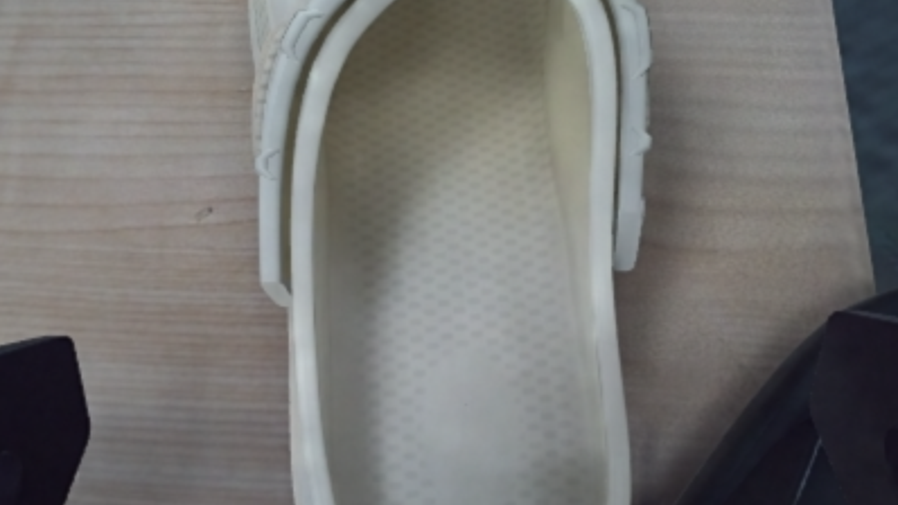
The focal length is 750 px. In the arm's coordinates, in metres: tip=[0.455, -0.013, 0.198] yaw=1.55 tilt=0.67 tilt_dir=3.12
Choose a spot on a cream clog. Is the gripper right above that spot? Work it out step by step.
Cream clog: at (486, 125)
Spot straight below the gripper: (442, 415)
Error right in the image: about 0.013 m
Error up in the image: about 0.082 m
Image right, in the arm's axes = (cos(yaw), sin(yaw)) = (cos(1.55), sin(1.55)) = (0.021, 1.000)
Image up, in the arm's axes = (-sin(yaw), cos(yaw)) = (-1.000, 0.021)
Move = error right * image right + error up * image up = 0.013 * (0.021, 1.000) + 0.082 * (-1.000, 0.021) = (-0.082, 0.015) m
Target = tip + move = (0.455, -0.013) + (-0.082, 0.015) = (0.373, 0.002) m
Length of the move = sqrt((-0.082)^2 + 0.015^2) = 0.083 m
Lined up (within 0.02 m)? 0.083 >= 0.02, so no
